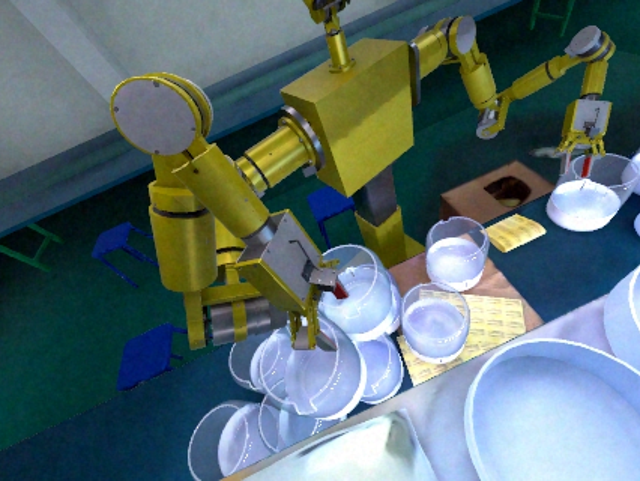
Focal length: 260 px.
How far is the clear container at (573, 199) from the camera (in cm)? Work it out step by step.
True span ≈ 18.2 cm
Edge pixels: (566, 172), (618, 209)
Span in the image = √((618 − 566)² + (209 − 172)²) = 64 px
Depth = focal length × true span / span in the image = 260 × 18.2 / 64 = 73.9 cm
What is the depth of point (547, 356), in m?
0.319
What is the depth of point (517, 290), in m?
0.816
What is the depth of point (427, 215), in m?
2.008
